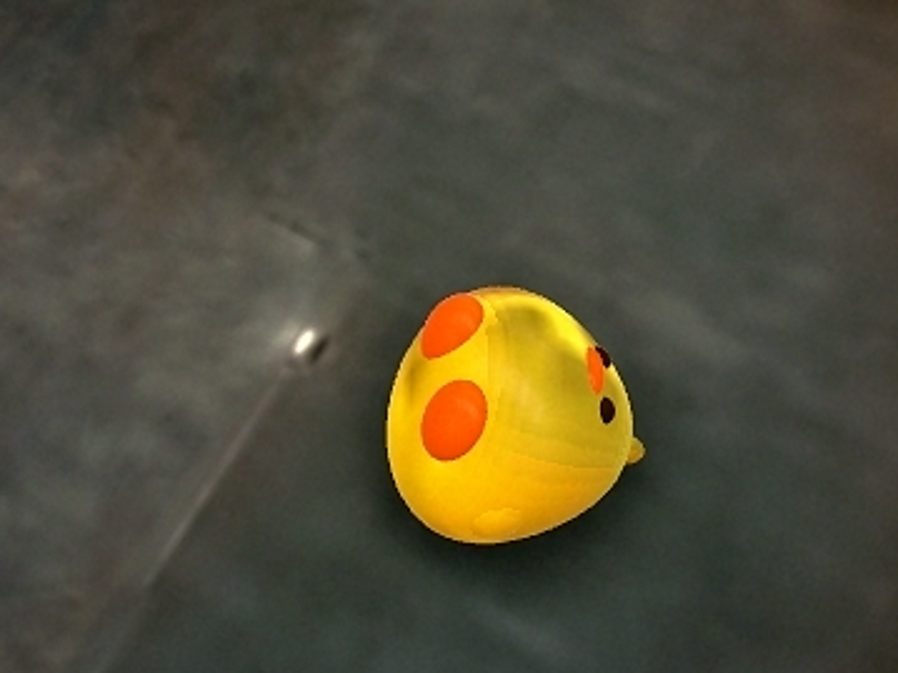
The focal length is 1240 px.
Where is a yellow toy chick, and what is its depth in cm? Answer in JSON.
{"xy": [524, 456], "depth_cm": 15.7}
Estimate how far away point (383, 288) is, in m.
0.202
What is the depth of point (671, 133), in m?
0.205
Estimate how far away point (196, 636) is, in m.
0.186
